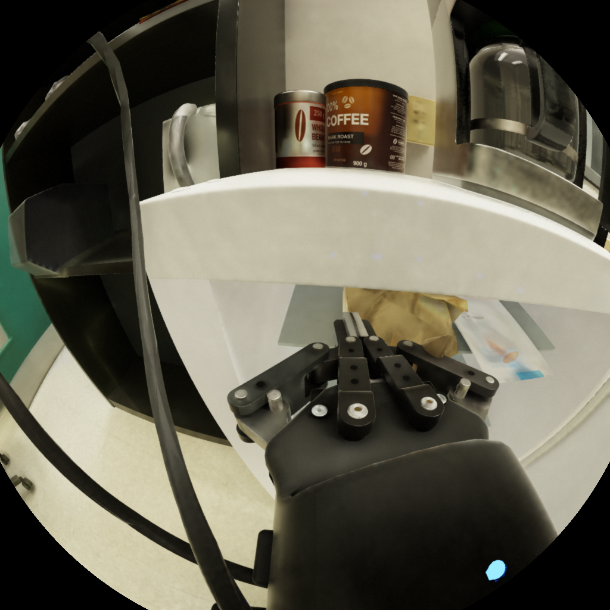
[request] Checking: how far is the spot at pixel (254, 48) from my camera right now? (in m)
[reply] 0.188 m.
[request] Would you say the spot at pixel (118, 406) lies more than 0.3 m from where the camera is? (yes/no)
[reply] Yes.
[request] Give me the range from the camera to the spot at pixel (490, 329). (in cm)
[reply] 24.4 cm.
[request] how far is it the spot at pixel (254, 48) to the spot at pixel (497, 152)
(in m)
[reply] 0.342 m.
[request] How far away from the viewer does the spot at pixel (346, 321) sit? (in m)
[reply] 0.149 m.
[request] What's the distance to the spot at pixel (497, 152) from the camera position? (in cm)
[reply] 12.3 cm.
